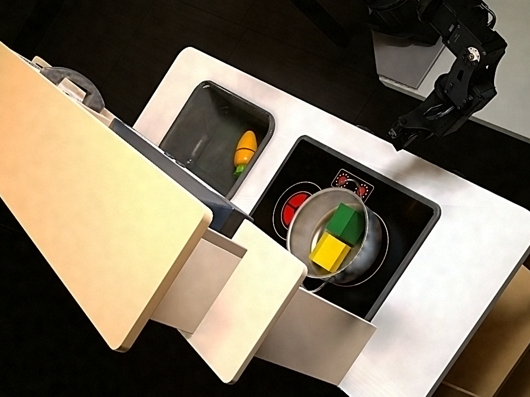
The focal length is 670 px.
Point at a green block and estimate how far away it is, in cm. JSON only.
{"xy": [346, 222], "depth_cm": 85.1}
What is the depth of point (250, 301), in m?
0.609
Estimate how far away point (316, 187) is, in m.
0.957
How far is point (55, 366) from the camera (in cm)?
213.8
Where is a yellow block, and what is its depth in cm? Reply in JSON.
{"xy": [336, 252], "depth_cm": 85.7}
